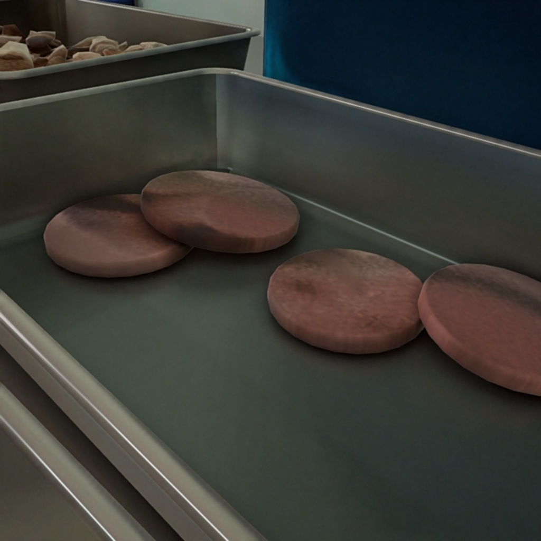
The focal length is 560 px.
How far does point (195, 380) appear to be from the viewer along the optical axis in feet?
0.569

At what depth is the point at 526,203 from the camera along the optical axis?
0.207 m

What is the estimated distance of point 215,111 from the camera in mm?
298

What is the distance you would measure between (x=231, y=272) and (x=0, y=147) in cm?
10.8

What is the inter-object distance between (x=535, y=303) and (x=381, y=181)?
8.4cm

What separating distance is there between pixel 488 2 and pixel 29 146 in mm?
201

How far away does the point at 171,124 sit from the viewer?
11.18 inches

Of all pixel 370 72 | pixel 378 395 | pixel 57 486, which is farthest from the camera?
pixel 370 72

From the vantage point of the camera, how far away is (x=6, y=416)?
0.293 feet

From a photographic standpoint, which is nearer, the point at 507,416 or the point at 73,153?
the point at 507,416

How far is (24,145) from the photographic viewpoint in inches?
9.31

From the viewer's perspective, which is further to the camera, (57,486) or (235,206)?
(235,206)

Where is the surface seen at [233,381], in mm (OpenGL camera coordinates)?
(-11, -34, -173)

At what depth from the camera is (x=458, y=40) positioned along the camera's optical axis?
24.7cm

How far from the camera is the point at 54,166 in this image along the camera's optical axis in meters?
0.247

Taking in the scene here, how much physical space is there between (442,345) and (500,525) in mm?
56

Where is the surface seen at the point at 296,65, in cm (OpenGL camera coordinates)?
(1.4, 11.5, -31.6)
